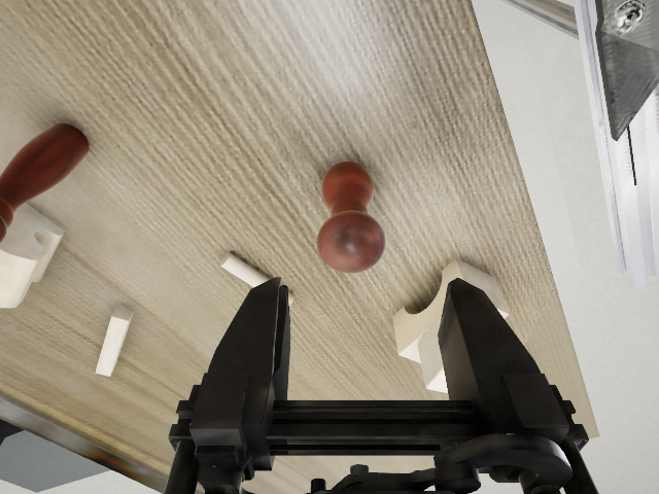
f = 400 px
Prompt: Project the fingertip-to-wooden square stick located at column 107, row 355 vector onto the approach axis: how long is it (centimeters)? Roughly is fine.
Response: 7

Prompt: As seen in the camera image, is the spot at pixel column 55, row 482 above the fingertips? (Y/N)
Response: N.

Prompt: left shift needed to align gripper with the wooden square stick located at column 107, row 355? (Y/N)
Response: Y.

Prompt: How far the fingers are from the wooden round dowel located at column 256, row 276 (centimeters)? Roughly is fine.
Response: 11

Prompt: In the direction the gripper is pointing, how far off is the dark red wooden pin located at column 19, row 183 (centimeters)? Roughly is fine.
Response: 4

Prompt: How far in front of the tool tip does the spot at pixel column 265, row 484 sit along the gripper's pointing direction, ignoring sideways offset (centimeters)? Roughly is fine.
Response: 8

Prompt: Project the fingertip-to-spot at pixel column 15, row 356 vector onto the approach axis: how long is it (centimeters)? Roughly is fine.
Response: 8

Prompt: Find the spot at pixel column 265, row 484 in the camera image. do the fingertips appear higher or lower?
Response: Higher.

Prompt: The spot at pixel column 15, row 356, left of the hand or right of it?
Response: left

